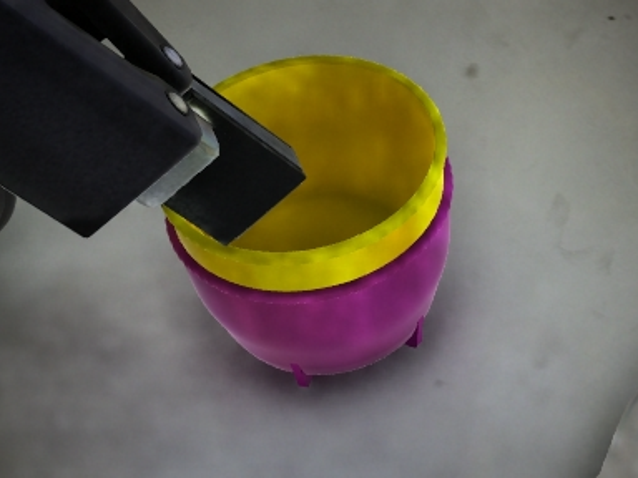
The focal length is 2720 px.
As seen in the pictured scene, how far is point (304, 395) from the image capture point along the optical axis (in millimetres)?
561

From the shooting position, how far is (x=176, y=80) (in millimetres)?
462

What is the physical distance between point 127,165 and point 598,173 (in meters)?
0.177

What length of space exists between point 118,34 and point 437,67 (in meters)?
0.179

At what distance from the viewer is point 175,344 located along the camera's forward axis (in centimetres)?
57.7

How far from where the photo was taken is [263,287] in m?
0.533

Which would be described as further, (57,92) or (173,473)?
(173,473)

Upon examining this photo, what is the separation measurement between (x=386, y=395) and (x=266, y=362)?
0.084ft

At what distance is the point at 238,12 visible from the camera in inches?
25.66

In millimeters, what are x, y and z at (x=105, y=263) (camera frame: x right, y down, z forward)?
(-47, 5, 598)

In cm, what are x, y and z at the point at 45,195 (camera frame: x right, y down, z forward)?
(-4.5, -0.7, 44.2)

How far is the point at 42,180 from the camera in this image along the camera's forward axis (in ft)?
1.443

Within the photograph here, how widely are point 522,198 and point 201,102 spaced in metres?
0.135

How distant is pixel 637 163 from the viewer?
1.952ft

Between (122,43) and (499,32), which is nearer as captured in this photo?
(122,43)

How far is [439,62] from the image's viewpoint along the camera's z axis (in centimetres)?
62.8

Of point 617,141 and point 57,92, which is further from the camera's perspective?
point 617,141
